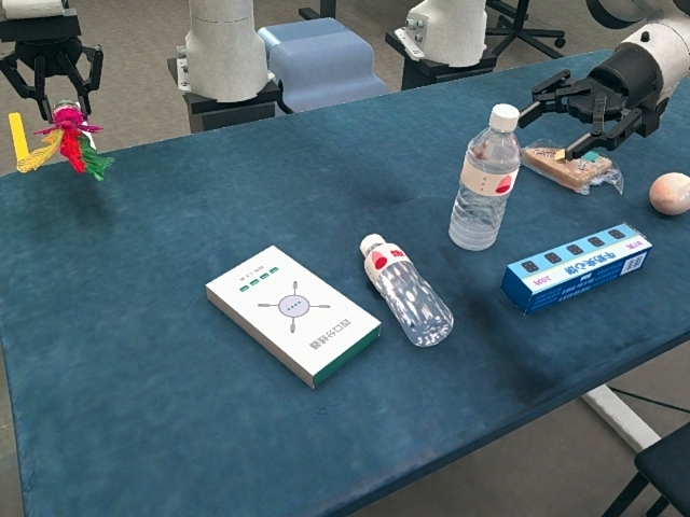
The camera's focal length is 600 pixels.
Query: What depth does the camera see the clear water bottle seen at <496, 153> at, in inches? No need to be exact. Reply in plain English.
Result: The camera's distance to the clear water bottle seen at <496, 153> comes out to 29 in.
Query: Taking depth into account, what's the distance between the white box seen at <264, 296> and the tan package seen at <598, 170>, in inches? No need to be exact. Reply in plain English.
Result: distance from the white box seen at <264, 296> to the tan package seen at <598, 170> is roughly 24 in
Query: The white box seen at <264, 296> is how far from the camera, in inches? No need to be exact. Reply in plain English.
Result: The white box seen at <264, 296> is at a depth of 29 in.
